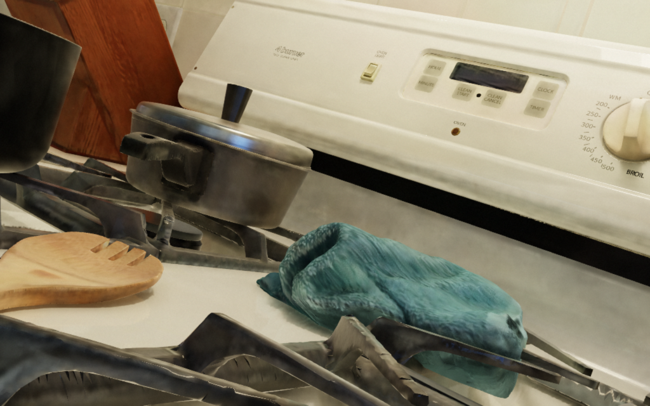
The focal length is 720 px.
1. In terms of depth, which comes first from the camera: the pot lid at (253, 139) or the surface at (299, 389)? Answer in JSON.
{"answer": "surface at (299, 389)"}
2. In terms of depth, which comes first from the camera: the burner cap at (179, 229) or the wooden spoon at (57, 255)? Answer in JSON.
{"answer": "wooden spoon"}
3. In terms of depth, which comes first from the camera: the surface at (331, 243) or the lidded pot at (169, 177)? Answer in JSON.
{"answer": "surface at (331, 243)"}
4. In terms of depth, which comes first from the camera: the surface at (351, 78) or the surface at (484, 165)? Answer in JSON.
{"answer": "surface at (484, 165)"}
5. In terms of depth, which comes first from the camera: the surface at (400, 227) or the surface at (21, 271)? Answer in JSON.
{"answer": "surface at (21, 271)"}
